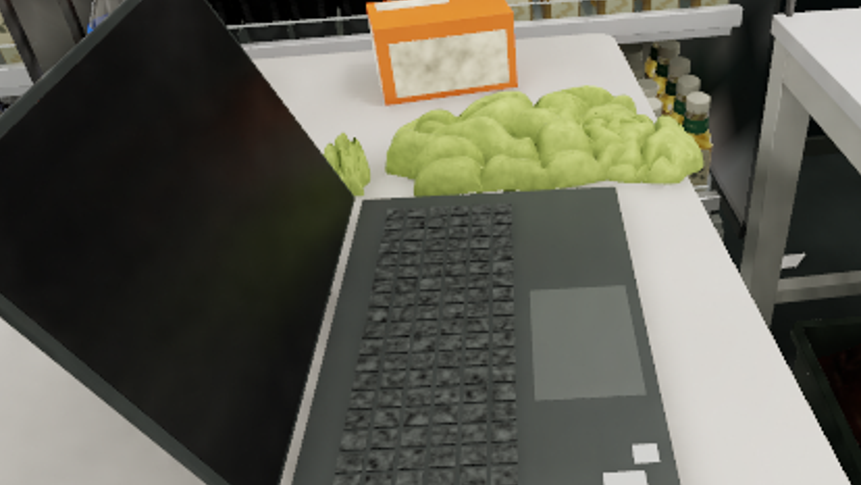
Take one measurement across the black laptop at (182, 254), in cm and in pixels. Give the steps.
Real size ≈ 23.1 cm
Endpoints: (29, 89), (305, 387)
Apparent size = sqrt((305 - 29)^2 + (387 - 89)^2) = 406 px
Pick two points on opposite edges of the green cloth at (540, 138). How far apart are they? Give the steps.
Real size ≈ 28.4 cm
Endpoints: (389, 146), (685, 132)
Apparent size = sqrt((685 - 389)^2 + (146 - 132)^2) = 296 px
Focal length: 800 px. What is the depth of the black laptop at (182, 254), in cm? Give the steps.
Distance = focal length * real size / apparent size = 800 * 23.1 / 406 = 45.5 cm
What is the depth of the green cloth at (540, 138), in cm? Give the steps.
Distance = focal length * real size / apparent size = 800 * 28.4 / 296 = 76.8 cm
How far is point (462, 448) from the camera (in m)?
0.49
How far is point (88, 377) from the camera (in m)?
0.38
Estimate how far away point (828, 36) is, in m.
1.02
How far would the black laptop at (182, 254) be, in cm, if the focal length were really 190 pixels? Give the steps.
Distance = focal length * real size / apparent size = 190 * 23.1 / 406 = 10.8 cm
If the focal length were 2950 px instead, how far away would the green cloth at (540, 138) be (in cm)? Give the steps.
Distance = focal length * real size / apparent size = 2950 * 28.4 / 296 = 283.0 cm
